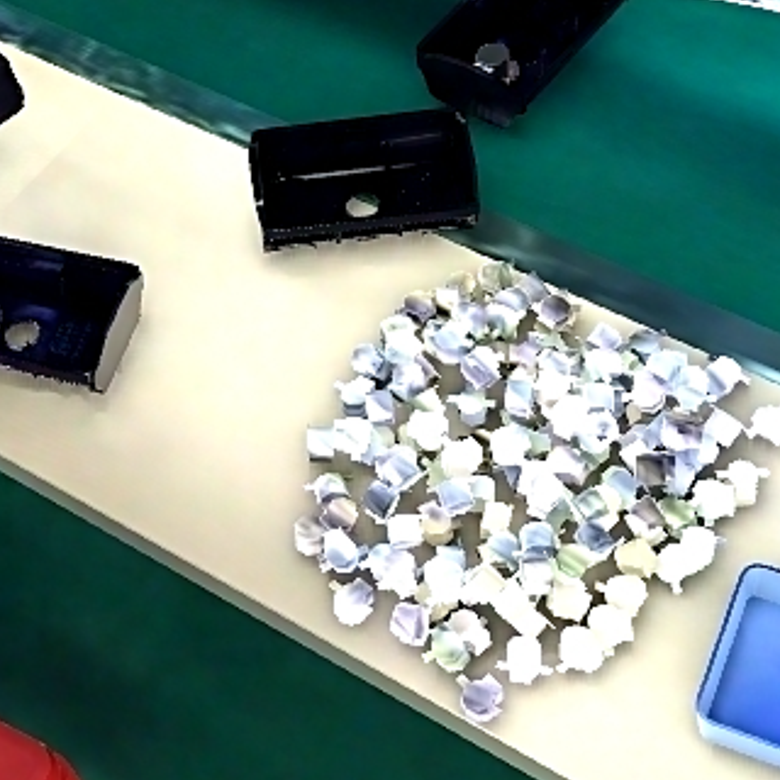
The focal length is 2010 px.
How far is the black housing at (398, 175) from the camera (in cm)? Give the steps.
True size ≈ 18.7 cm
Edges: (254, 192), (477, 166)
Size in pixels = √((477 − 254)² + (192 − 166)²) = 225 px
Depth = focal length × true size / size in pixels = 2010 × 18.7 / 225 = 167.1 cm
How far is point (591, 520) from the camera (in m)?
1.452
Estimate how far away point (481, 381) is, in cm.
155.1
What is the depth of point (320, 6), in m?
1.940
